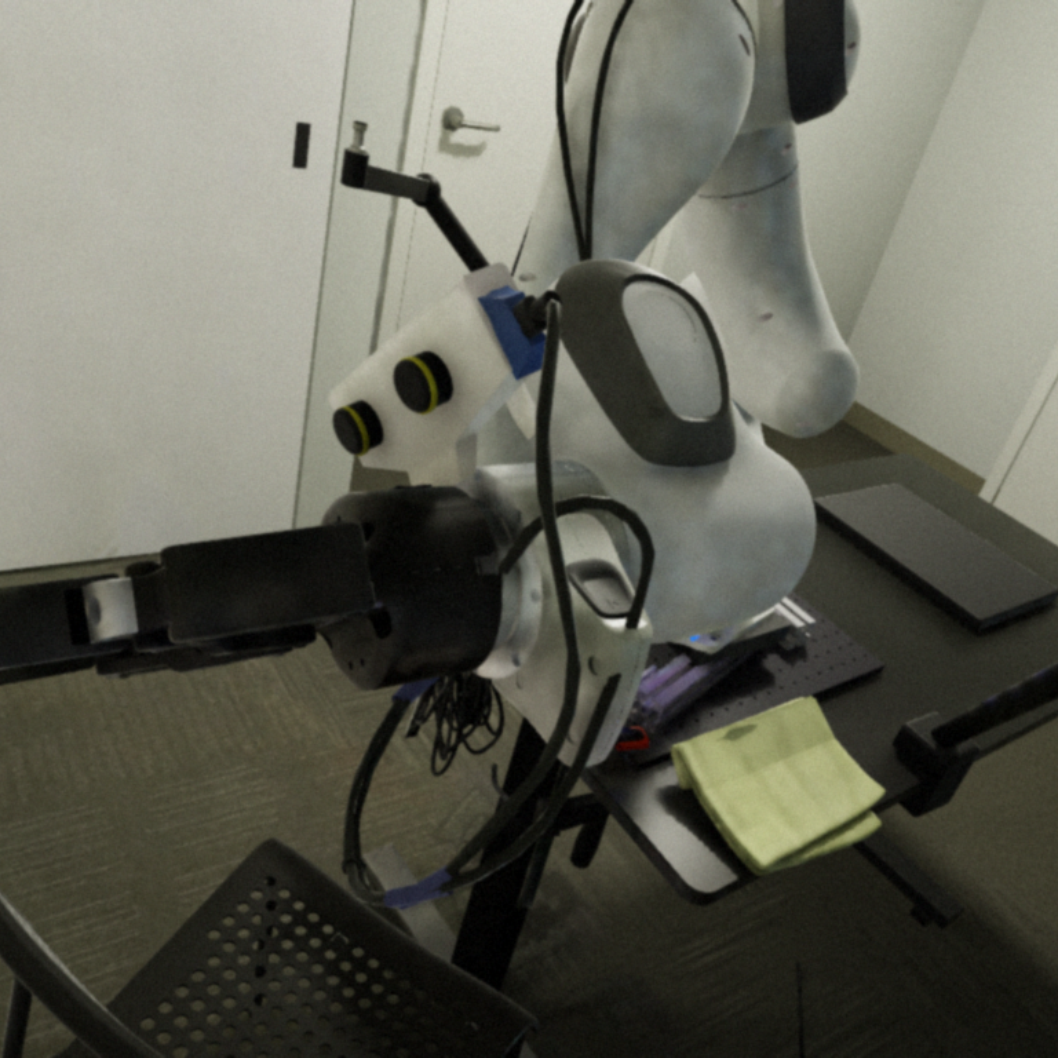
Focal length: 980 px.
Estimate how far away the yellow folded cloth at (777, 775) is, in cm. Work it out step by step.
Actual size ≈ 15.9 cm
Edge pixels: (755, 715), (809, 859)
Size in pixels = √((809 - 755)² + (859 - 715)²) = 154 px
Distance from the camera = focal length × actual size / size in pixels = 980 × 15.9 / 154 = 101.2 cm
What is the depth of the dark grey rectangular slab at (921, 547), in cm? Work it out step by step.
Actual size ≈ 34.2 cm
Edge pixels: (840, 494), (1021, 612)
Size in pixels = √((1021 - 840)² + (612 - 494)²) = 216 px
Distance from the camera = focal length × actual size / size in pixels = 980 × 34.2 / 216 = 155.2 cm
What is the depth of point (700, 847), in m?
0.96
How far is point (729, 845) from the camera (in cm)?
96.5
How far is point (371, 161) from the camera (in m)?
2.10
